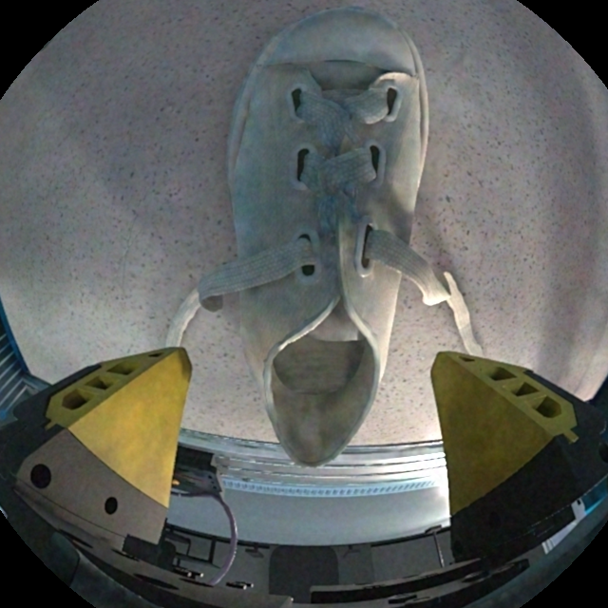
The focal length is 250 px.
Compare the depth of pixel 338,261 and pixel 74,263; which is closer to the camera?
Pixel 338,261.

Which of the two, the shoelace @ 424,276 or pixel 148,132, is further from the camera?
Pixel 148,132.

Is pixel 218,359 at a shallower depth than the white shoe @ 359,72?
No.

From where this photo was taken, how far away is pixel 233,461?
27.1 centimeters.

